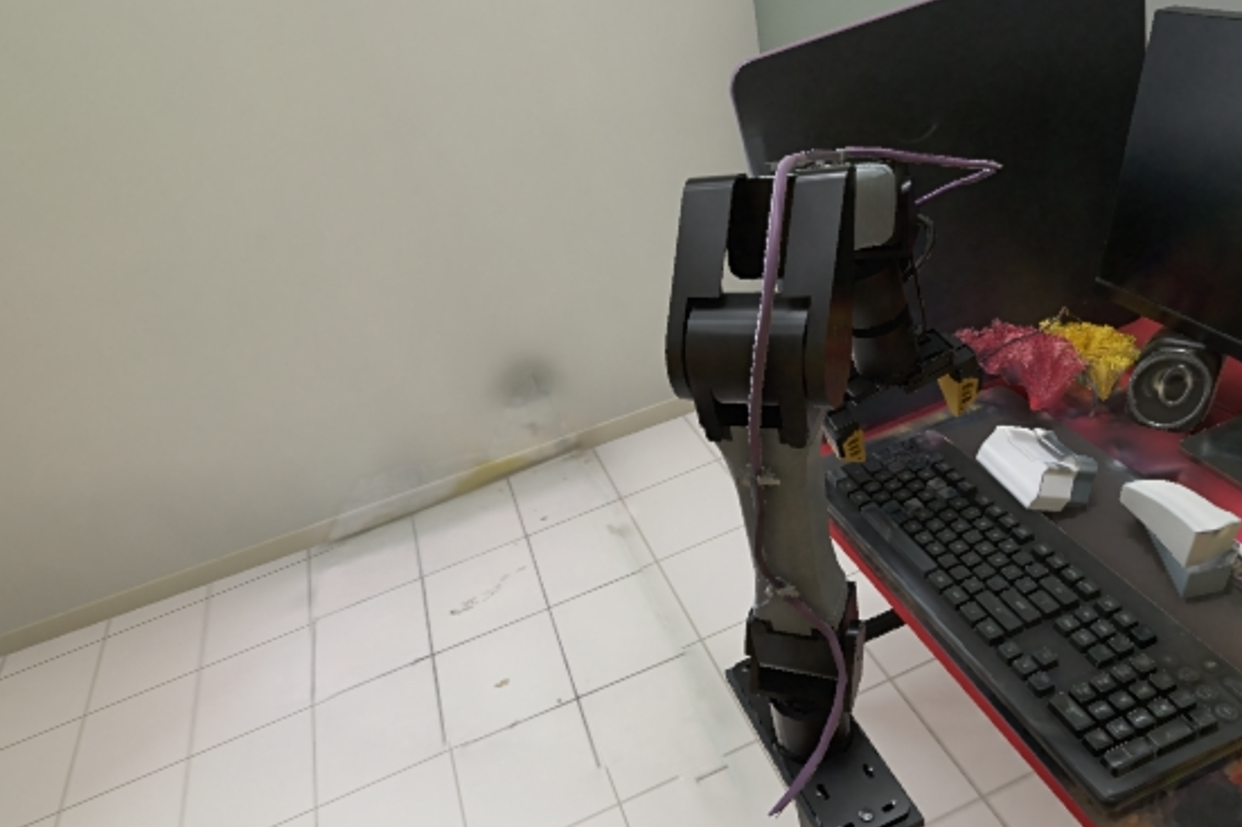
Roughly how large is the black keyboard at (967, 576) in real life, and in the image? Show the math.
True size ≈ 44.4 cm
Edges: (831, 468), (1203, 765)
Apparent size = √((1203 - 831)² + (765 - 468)²) = 476 px
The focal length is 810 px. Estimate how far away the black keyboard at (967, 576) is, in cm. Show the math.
Distance = focal length · true size / apparent size = 810 · 44.4 / 476 = 75.6 cm
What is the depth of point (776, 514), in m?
0.51
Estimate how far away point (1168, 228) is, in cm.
83.8
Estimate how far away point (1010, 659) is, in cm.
68.7
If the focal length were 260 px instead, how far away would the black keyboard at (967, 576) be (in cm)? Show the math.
Distance = focal length · true size / apparent size = 260 · 44.4 / 476 = 24.3 cm
